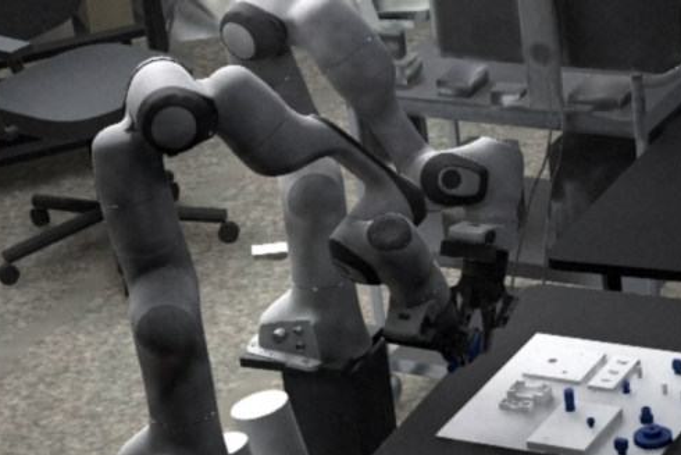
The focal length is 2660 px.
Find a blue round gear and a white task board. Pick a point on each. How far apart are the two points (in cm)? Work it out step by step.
Blue round gear: pixel (648, 441), depth ≈ 425.3 cm
White task board: pixel (602, 368), depth ≈ 450.5 cm
Gap across the image ≈ 12.5 cm
Depth gap = 450.5 - 425.3 = 25.2 cm
Straight-line distance = √(gap across the image² + depth gap²) = √(12.5² + 25.2²) = 28.1 cm
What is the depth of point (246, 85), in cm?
401.3
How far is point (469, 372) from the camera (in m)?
4.582
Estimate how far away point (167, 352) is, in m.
4.076
